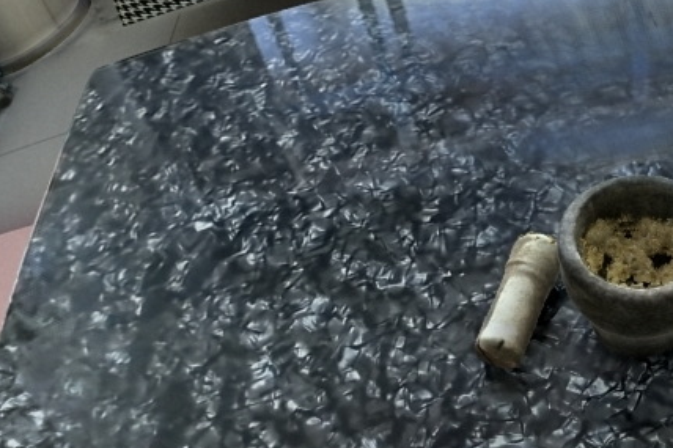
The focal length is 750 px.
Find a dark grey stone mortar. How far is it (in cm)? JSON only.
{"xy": [599, 219], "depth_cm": 50.1}
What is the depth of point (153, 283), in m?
0.66
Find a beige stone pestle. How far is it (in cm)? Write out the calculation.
Position in the image: (513, 323)
Endpoints: (495, 365), (545, 236)
Size in the image = √((545 − 495)² + (365 − 236)²) = 138 px
Physical size ≈ 10.2 cm
Distance = focal length × physical size / size in the image = 750 × 10.2 / 138 = 55.4 cm
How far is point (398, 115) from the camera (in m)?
0.73
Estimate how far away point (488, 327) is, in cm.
51.7
